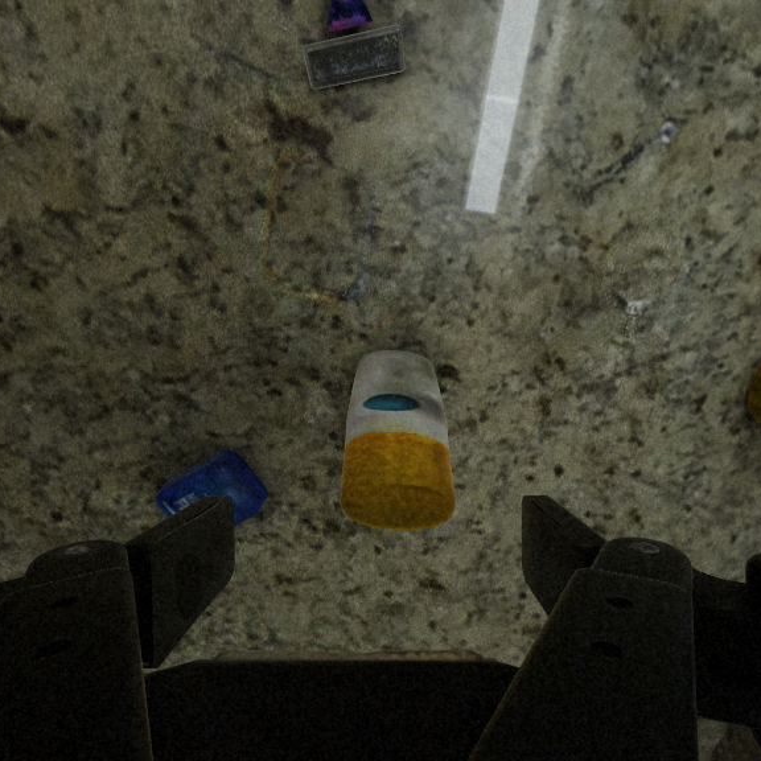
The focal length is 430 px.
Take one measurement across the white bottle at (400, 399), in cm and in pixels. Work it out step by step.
Real size ≈ 3.9 cm
Edge pixels: (351, 397), (442, 401)
Size in the image = √((442 − 351)² + (401 − 397)²) = 91 px
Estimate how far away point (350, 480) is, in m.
0.126
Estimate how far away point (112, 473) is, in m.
0.254
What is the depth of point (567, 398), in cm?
23.9
